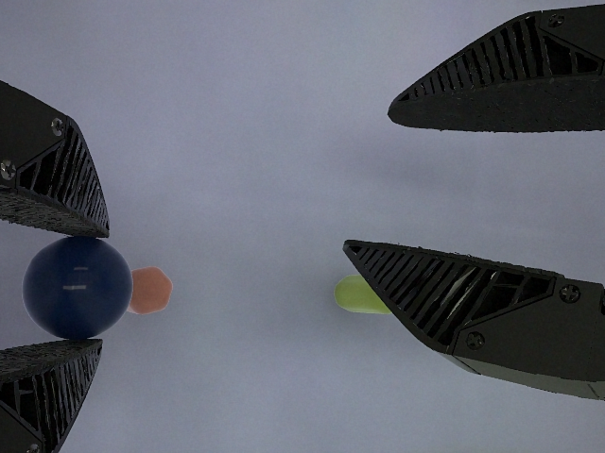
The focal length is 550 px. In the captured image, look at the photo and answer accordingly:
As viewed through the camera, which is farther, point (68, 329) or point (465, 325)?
point (68, 329)

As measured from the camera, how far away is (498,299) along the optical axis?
14.3cm

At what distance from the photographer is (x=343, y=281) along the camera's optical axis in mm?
303

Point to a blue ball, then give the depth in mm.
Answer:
[71,290], 168 mm

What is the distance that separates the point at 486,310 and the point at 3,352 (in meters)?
0.133

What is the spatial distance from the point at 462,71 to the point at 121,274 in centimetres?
12.8

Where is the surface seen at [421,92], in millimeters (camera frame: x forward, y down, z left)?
(182, -45, -39)

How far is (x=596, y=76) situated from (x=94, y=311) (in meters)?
0.161

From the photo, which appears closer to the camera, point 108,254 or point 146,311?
point 108,254

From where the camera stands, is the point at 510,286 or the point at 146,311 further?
the point at 146,311

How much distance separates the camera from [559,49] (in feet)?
0.522

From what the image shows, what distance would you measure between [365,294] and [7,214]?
6.81 inches

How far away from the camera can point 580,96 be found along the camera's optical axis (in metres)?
0.155

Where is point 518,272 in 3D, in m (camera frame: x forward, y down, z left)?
(0.136, 0.011, -0.054)

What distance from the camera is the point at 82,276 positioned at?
170mm

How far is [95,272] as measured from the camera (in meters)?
0.172

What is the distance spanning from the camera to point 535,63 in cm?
16.4

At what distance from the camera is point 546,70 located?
0.155m
